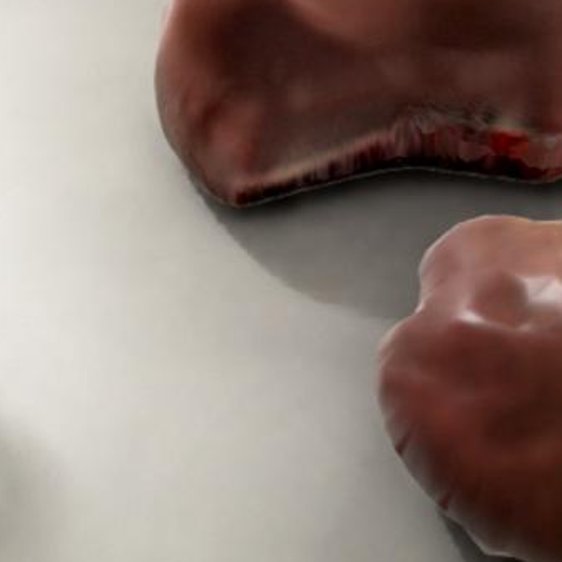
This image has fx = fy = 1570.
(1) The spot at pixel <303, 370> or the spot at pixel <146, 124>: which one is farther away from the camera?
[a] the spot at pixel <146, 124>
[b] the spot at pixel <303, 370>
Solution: [a]
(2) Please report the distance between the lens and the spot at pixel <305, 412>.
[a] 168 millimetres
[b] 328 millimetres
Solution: [b]
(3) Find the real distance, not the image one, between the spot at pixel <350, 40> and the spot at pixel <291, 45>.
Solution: 14 millimetres.
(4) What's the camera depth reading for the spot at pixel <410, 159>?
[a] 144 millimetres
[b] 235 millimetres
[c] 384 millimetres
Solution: [c]
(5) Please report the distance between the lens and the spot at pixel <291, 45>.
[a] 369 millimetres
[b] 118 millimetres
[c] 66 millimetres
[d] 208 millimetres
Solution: [a]
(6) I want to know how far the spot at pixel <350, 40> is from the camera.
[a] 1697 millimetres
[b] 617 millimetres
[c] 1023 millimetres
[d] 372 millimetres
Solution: [d]
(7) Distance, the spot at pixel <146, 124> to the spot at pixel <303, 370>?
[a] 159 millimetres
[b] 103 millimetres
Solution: [b]
